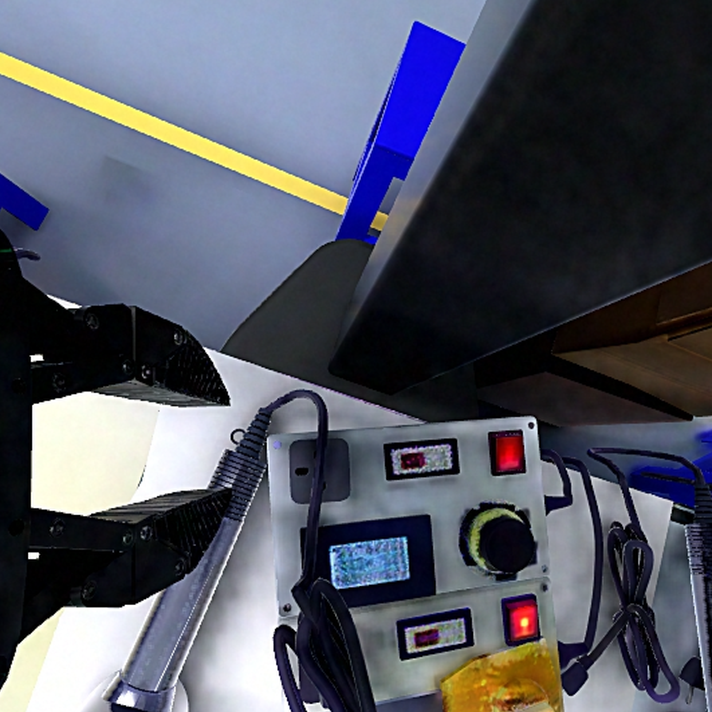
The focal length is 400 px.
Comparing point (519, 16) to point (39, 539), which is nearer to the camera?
point (39, 539)

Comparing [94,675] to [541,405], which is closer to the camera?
[94,675]

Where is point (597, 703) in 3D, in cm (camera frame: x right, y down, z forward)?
(21.4, 30.7, 30.0)

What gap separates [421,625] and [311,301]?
0.657 meters

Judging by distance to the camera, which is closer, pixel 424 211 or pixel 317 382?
pixel 424 211

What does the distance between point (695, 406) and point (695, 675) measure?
573 mm

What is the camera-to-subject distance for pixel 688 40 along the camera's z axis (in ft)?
0.431

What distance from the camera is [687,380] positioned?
2.041 feet

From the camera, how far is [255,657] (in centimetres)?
26.8

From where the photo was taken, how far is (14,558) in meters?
0.064

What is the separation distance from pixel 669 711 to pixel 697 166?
0.449 m

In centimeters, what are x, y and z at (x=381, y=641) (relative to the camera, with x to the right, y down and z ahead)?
(1.7, 18.0, 22.1)

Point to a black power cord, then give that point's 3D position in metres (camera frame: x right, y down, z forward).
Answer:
(329, 621), at (-0.012, 0.129, 0.173)

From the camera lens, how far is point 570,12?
137 mm

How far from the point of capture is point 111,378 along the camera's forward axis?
4.48 inches

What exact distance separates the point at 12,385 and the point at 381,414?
10.62 inches

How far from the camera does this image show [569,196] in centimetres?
19.7

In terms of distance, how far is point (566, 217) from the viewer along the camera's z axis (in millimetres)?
210
